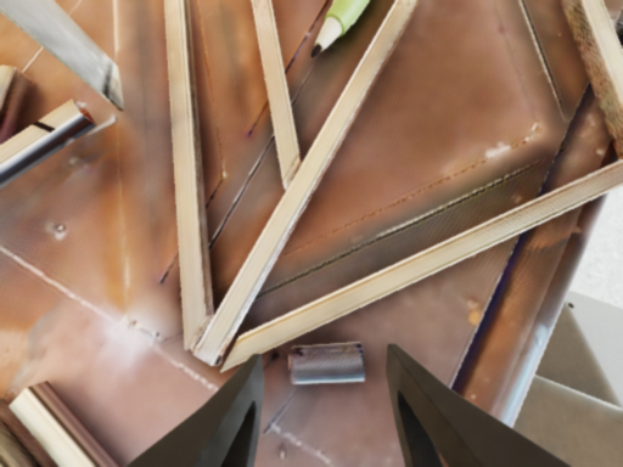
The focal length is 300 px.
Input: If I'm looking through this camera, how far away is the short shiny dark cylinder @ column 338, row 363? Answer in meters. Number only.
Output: 0.136
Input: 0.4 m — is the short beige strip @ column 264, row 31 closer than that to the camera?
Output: yes
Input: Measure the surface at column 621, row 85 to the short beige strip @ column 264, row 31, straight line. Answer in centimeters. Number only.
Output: 20.2
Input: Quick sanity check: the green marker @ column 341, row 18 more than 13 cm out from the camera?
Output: yes
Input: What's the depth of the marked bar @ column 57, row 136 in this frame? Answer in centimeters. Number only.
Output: 15.9
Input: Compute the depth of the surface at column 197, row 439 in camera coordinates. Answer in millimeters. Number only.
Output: 61
